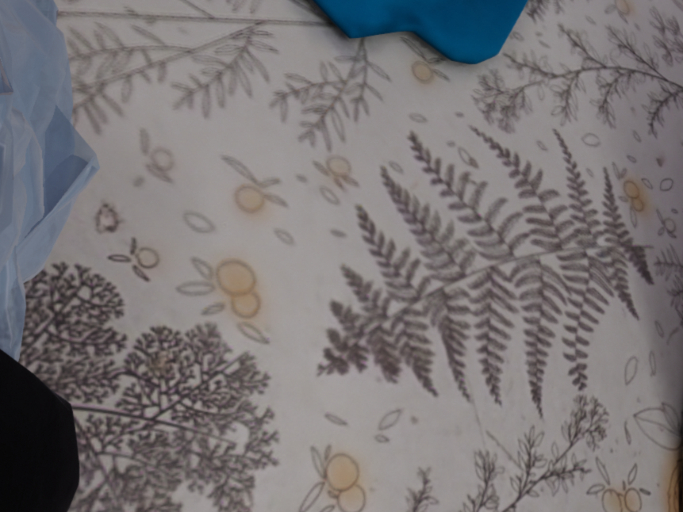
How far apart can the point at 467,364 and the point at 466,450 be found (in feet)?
0.087

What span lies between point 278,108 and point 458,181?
0.069 metres

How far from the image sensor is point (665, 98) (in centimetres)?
35.3

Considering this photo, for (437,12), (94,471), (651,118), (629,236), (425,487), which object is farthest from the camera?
(651,118)

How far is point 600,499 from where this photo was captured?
0.869ft

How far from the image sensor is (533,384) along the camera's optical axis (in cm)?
26.3

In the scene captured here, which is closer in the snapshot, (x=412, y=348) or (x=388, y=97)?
(x=412, y=348)

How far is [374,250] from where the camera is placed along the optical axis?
0.245m

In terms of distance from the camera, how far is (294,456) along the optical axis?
8.35 inches

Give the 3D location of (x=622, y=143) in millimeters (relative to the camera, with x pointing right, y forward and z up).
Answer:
(116, 327, 46)

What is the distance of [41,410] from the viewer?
0.086 m

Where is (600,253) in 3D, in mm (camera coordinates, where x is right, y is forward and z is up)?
(98, 300, 1)

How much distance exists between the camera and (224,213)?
221 mm

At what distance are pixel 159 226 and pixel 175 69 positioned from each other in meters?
0.048

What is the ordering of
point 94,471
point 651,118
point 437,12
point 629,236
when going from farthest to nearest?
point 651,118, point 629,236, point 437,12, point 94,471

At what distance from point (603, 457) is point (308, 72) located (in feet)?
0.530

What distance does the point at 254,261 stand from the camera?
0.728 ft

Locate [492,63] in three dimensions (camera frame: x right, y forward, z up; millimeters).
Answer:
(57, 298, 72)

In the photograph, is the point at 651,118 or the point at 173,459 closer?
the point at 173,459

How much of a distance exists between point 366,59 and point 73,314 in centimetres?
12.9

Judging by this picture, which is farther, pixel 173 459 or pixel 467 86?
pixel 467 86

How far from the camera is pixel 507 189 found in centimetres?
28.3

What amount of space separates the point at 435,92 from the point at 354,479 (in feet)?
0.443
